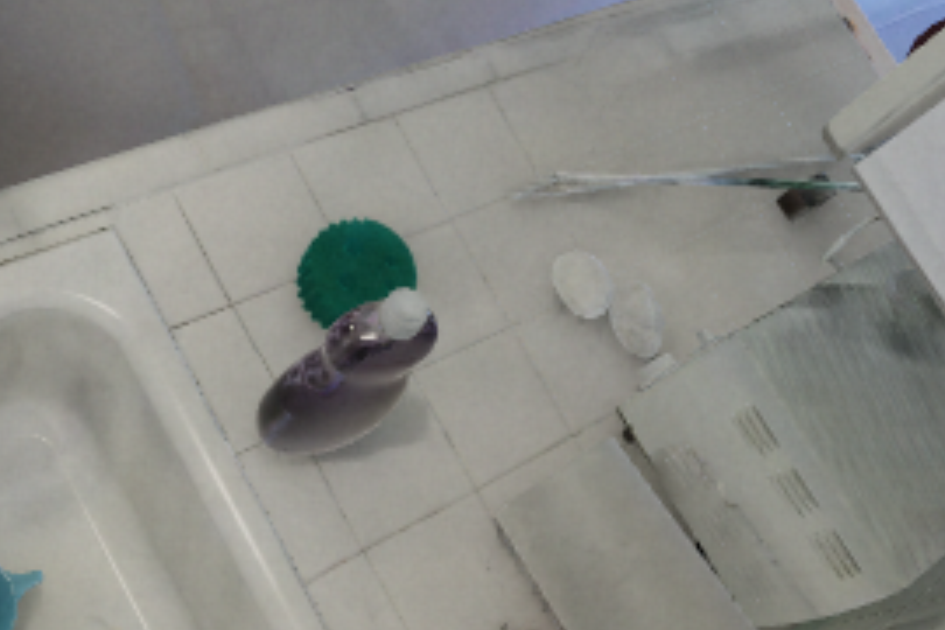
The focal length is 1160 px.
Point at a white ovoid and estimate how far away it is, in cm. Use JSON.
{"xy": [638, 309], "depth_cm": 101.2}
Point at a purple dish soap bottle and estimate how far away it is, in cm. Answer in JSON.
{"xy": [313, 411], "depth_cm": 79.7}
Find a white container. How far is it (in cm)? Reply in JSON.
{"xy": [621, 628], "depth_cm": 84.4}
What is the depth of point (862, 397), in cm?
87.8
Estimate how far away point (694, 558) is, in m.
0.87
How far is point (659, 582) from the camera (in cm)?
84.5
